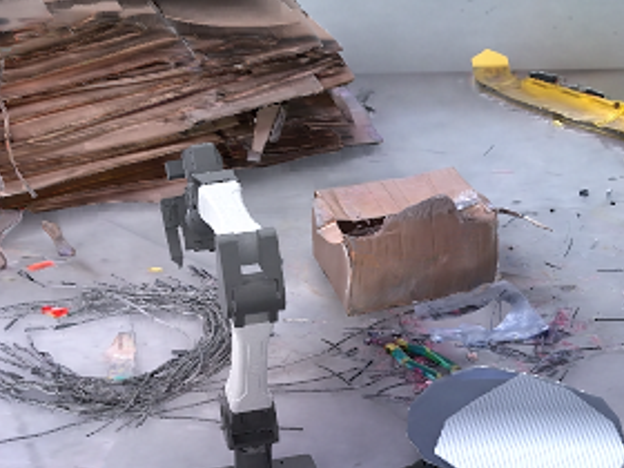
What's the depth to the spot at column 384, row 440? 3.65 m
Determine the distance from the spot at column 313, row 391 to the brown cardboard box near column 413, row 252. 0.35 m
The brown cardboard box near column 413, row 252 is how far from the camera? 3.99 m
